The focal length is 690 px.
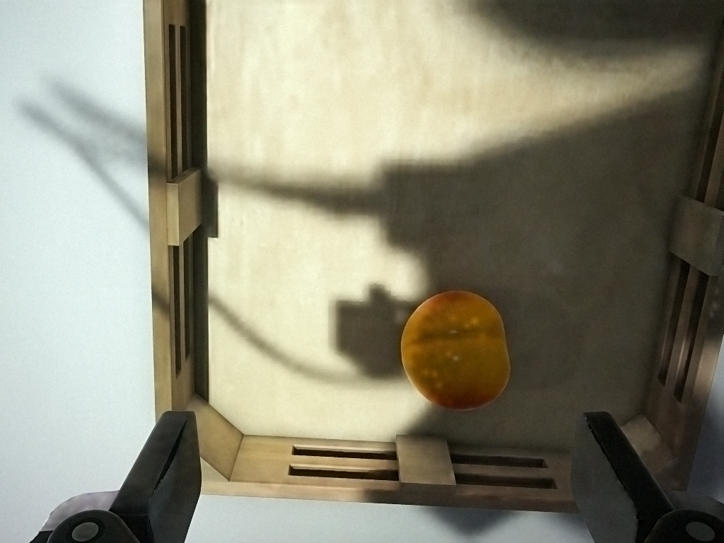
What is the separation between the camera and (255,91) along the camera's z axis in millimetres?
352

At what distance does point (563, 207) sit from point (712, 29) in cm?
11.2

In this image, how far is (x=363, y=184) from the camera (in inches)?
14.42

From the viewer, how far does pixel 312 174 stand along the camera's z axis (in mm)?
365

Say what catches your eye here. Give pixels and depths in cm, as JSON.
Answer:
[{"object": "round fruit", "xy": [462, 336], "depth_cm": 33.4}]

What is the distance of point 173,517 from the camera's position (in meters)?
0.132

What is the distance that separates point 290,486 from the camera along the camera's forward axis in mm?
365

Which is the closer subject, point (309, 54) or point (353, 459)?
point (309, 54)

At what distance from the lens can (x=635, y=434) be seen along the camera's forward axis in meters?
0.396

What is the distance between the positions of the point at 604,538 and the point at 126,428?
33.8cm

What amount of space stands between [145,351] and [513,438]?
0.731 feet

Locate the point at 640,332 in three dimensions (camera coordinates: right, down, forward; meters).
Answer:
(0.158, 0.035, 0.391)

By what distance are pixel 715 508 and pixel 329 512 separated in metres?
0.336

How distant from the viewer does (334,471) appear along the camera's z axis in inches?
15.13

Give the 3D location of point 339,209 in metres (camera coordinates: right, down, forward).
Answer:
(-0.012, -0.033, 0.370)

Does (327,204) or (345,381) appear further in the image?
(345,381)

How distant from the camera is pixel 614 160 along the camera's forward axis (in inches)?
14.28

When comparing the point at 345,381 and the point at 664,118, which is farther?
the point at 345,381
